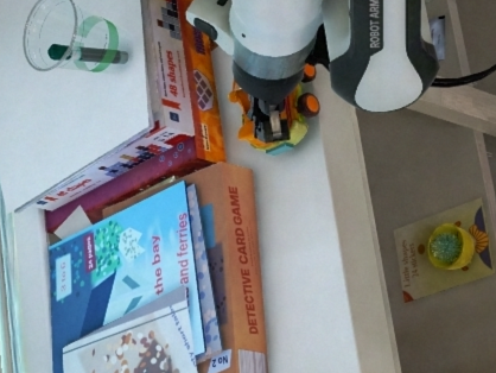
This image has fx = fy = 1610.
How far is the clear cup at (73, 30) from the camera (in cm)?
189.6
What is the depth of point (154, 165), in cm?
193.8
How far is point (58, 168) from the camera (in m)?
1.960
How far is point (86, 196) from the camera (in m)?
2.025
